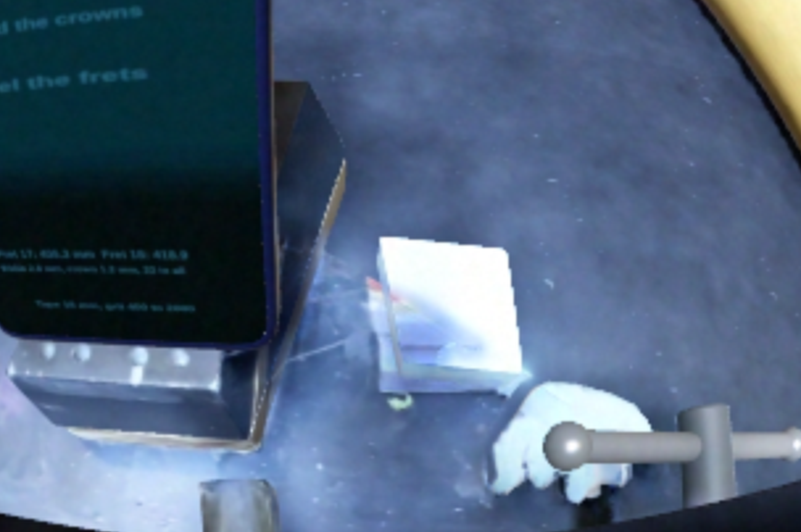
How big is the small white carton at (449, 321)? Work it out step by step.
Real size ≈ 4.6 cm
Edges: (449, 242), (449, 381)
Size in pixels = 381 - 242 = 139 px
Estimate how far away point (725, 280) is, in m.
0.205
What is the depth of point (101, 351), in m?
0.135
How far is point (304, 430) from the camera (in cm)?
18.3
